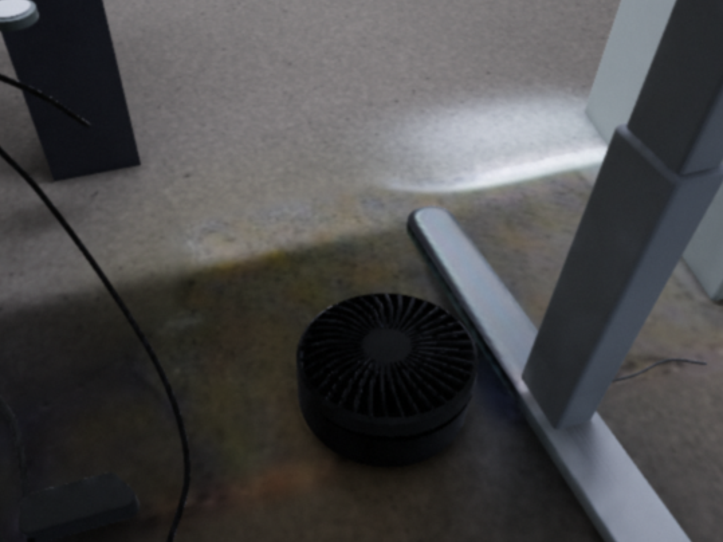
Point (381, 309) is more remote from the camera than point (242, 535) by 4.7 inches.
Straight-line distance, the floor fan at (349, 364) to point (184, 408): 8.5 inches.
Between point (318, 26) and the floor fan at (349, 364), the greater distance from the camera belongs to point (318, 26).
